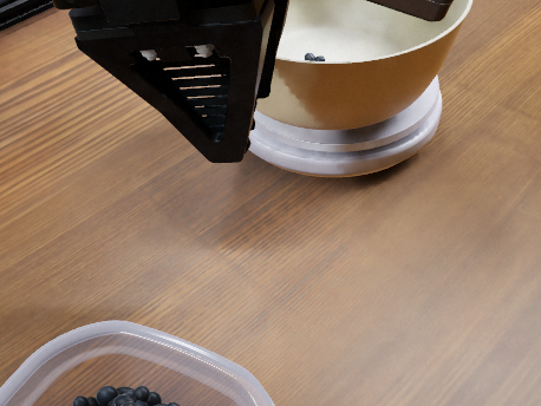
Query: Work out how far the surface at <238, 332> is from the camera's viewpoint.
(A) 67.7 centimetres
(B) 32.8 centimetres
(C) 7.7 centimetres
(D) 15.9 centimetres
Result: B
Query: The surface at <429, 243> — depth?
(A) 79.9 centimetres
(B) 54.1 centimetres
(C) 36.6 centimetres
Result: C
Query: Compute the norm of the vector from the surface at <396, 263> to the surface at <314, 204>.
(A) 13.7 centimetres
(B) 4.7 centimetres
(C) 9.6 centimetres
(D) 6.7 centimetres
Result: D
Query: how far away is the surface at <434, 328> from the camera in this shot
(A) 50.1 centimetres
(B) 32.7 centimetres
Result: B
